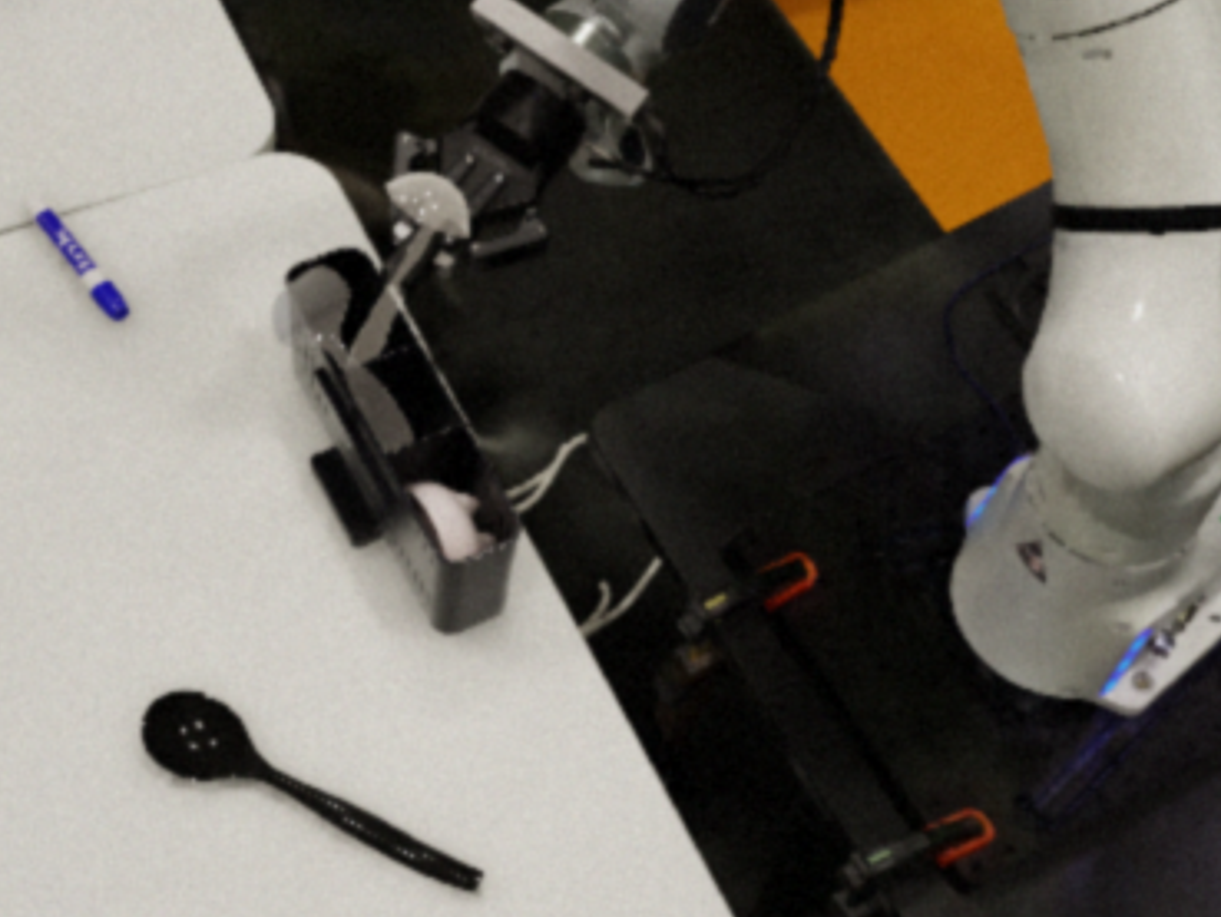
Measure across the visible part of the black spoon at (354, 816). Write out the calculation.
True size ≈ 24.8 cm
Endpoints: (146, 712), (482, 880)
Size in pixels = √((482 - 146)² + (880 - 712)²) = 376 px
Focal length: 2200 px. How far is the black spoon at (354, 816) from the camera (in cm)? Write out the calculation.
Depth = focal length · true size / size in pixels = 2200 · 24.8 / 376 = 145.1 cm
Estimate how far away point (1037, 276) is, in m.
1.672
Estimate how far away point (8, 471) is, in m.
1.541
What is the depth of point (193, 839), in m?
1.418
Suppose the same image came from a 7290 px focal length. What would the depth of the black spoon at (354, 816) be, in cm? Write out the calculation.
Depth = focal length · true size / size in pixels = 7290 · 24.8 / 376 = 480.8 cm
